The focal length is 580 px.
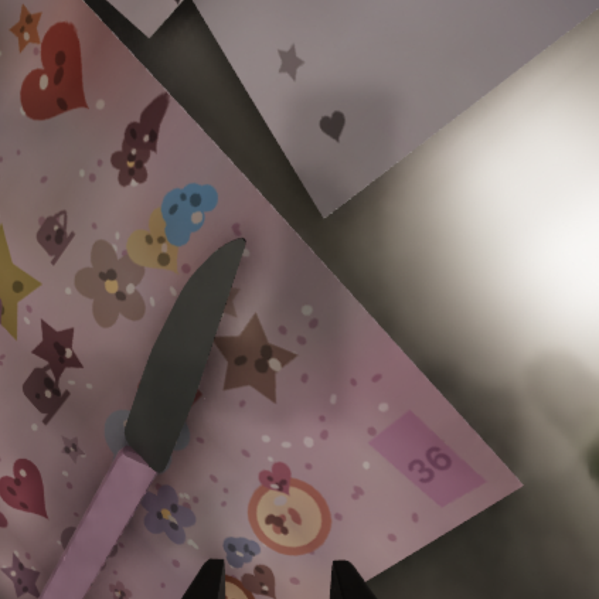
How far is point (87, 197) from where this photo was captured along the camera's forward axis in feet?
0.613

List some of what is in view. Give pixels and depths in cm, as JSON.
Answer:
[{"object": "paring knife", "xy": [162, 395], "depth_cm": 18.3}]

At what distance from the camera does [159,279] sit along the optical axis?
184mm

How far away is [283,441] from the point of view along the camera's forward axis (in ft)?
0.592

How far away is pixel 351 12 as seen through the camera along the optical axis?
0.513 ft

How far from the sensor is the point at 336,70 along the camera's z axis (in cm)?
15.9

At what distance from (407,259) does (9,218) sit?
0.136 meters

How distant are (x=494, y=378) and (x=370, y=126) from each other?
7.7 cm

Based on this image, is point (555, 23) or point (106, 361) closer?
point (555, 23)

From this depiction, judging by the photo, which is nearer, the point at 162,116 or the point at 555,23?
the point at 555,23

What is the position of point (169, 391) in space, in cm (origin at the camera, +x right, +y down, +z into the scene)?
(-4.2, 3.0, 18.2)

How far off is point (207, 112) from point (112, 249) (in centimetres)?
5.4

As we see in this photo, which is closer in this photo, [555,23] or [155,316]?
[555,23]

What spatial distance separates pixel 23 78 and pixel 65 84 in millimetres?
16

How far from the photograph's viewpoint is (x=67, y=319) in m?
0.196

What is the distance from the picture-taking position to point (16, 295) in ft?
0.658

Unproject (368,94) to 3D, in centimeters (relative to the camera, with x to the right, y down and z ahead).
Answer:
(1.8, -5.5, 15.8)

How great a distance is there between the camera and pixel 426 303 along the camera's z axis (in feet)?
0.540
